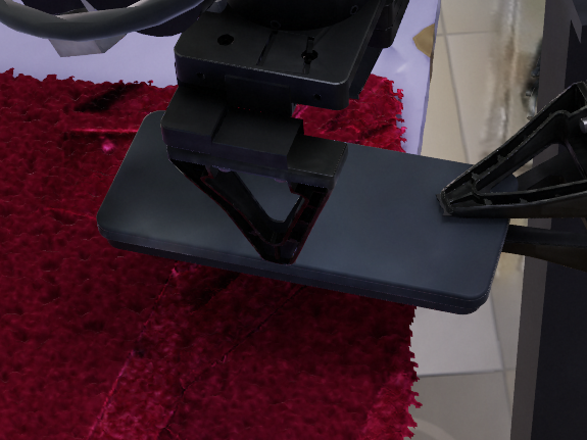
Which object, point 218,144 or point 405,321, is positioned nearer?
point 218,144

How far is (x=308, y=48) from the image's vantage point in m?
0.626

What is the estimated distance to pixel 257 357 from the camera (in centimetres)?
76.2

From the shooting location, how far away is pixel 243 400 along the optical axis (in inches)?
29.43

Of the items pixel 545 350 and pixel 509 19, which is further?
pixel 509 19

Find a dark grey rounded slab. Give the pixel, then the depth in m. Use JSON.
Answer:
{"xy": [249, 272], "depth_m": 0.726}

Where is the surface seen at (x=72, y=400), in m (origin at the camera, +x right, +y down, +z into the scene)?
(-0.092, 0.076, 0.751)

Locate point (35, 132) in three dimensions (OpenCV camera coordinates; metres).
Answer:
(-0.124, -0.042, 0.858)

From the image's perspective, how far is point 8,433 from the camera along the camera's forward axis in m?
0.741

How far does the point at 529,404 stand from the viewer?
4.210ft

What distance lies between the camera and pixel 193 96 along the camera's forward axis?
0.637 metres

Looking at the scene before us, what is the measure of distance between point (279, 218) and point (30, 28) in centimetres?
20.6

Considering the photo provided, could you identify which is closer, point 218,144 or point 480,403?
point 218,144

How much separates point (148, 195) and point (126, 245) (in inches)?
0.91

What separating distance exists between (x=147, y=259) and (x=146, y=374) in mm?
64

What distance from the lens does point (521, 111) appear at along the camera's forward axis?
210.5 cm

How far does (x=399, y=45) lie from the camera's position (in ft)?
2.945

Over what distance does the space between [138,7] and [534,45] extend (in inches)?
67.75
